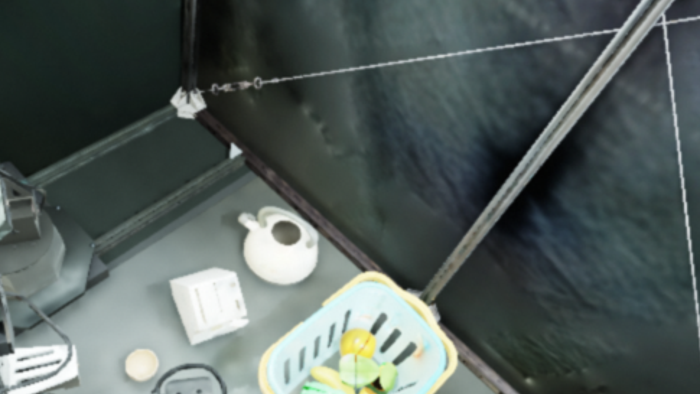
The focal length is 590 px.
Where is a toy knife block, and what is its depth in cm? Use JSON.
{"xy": [212, 289], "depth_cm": 82.8}
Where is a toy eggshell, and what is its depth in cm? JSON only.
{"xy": [139, 358], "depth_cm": 86.8}
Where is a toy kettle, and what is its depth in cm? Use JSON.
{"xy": [285, 256], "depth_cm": 96.4}
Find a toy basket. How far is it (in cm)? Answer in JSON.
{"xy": [407, 315], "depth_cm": 89.2}
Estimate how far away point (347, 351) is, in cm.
91.7
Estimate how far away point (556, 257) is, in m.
0.78
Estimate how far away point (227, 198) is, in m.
1.07
